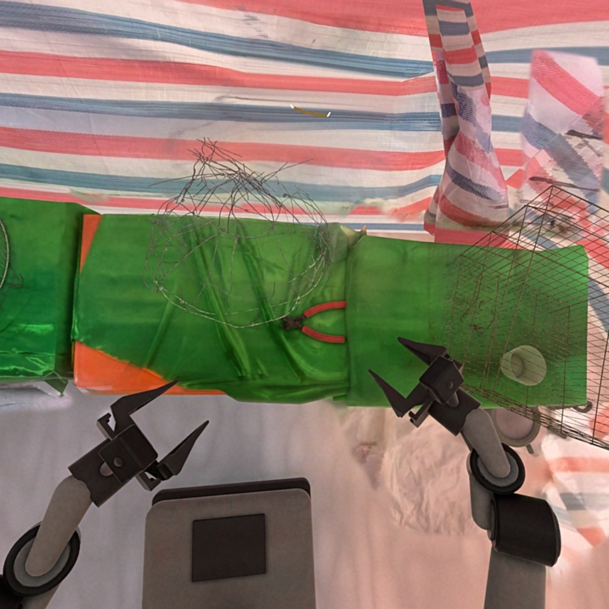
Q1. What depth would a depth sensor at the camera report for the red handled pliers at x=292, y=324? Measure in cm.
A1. 83.1 centimetres

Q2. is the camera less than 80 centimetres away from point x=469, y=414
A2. yes

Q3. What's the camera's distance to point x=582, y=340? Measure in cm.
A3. 86.1 centimetres

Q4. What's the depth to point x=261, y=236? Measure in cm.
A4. 88.0 centimetres

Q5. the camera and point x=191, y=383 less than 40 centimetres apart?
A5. no

